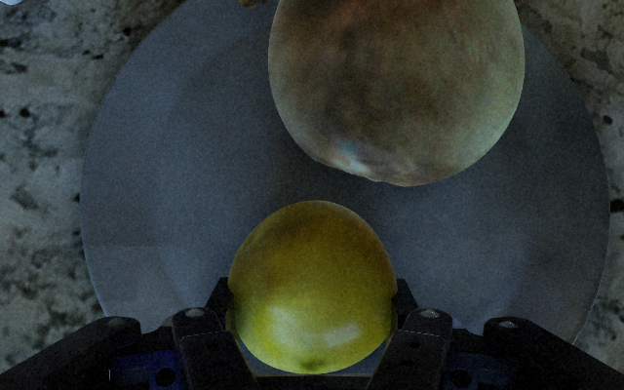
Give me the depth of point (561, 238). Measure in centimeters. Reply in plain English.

Roughly 21.6 centimetres.

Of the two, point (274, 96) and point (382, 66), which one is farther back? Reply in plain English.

The more distant is point (274, 96).

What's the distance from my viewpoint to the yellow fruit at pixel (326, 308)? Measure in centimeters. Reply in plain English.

Close to 15.5 centimetres.

